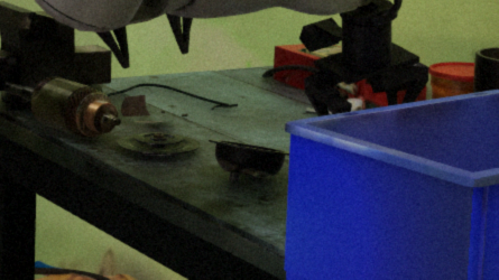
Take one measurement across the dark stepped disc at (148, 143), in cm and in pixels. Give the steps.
True size ≈ 11.1 cm
Endpoints: (117, 143), (200, 143)
Size in pixels = 200 - 117 = 83 px
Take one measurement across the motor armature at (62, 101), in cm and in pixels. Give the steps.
True size ≈ 6.9 cm
Endpoints: (54, 127), (70, 80)
Size in pixels = sqrt((70 - 54)^2 + (127 - 80)^2) = 50 px
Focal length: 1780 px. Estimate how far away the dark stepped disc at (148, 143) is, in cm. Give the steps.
Distance from the camera = focal length * true size / size in pixels = 1780 * 11.1 / 83 = 238.0 cm
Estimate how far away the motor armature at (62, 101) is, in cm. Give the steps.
Distance from the camera = focal length * true size / size in pixels = 1780 * 6.9 / 50 = 245.6 cm
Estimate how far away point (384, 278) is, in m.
1.728
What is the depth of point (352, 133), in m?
1.862
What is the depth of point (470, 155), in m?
1.981
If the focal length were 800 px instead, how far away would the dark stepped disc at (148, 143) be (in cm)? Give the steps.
Distance from the camera = focal length * true size / size in pixels = 800 * 11.1 / 83 = 107.0 cm
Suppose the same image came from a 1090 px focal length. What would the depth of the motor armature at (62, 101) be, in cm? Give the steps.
Distance from the camera = focal length * true size / size in pixels = 1090 * 6.9 / 50 = 150.4 cm
